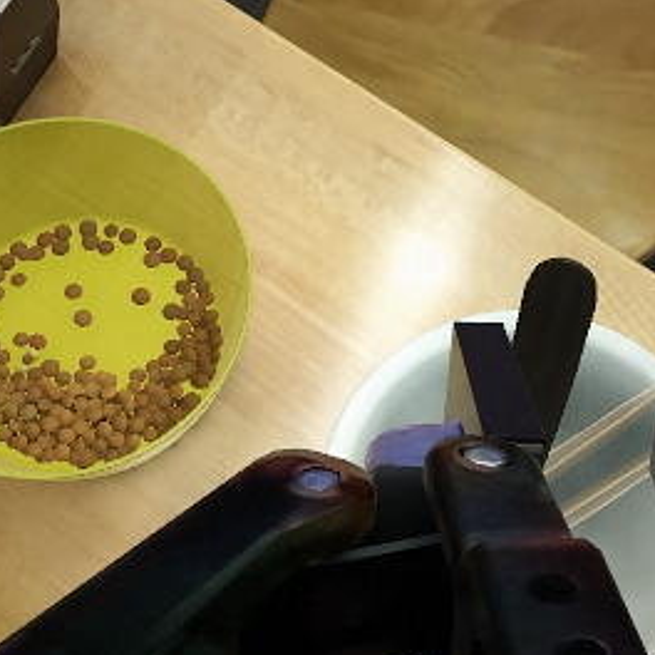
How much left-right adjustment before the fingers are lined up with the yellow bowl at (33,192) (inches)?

5.7 inches to the left

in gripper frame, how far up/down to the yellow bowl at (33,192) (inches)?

1.5 inches down

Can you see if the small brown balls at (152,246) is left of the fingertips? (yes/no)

yes

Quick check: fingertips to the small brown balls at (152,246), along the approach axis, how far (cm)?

approx. 24.5 centimeters

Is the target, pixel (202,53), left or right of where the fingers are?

left

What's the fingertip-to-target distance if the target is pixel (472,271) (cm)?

approx. 25.6 centimeters

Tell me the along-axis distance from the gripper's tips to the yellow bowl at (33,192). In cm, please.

approx. 24.3 centimeters

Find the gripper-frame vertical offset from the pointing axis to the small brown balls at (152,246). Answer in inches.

2.3 inches down

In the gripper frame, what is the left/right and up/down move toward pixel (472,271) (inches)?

0.2 inches to the right / 2.7 inches down

